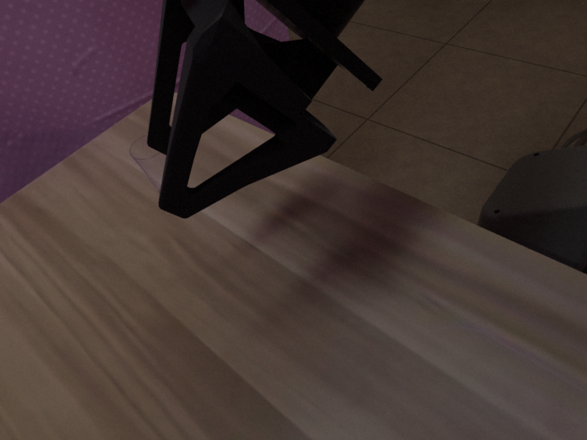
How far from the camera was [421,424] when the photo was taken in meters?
0.242

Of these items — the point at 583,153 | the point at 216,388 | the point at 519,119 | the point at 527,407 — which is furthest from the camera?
the point at 519,119

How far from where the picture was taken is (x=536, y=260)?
0.296m

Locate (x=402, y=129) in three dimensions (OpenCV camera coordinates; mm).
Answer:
(393, -329, 1521)

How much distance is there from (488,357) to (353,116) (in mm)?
1440

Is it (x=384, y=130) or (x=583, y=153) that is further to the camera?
(x=384, y=130)

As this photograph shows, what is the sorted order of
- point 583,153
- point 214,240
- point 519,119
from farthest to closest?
point 519,119, point 583,153, point 214,240

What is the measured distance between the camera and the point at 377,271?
0.310 metres

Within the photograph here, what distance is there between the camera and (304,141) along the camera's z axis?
0.170m

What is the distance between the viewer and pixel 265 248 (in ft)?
1.114

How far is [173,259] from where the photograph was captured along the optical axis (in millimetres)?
347

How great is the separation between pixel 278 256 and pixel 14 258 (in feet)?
0.794

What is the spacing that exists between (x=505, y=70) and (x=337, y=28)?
69.09 inches

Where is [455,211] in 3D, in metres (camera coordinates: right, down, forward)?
(0.483, -0.026, 1.252)

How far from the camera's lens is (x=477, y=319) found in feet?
0.905

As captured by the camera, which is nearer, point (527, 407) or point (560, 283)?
point (527, 407)

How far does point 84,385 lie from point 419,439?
22.1 centimetres

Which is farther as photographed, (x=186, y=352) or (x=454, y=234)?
(x=454, y=234)

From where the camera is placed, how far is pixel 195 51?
139mm

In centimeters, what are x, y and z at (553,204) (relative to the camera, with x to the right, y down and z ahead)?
(43.7, -2.6, 70.6)

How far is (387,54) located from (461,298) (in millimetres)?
1774

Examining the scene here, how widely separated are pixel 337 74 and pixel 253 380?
171.3cm

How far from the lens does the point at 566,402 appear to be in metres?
0.238
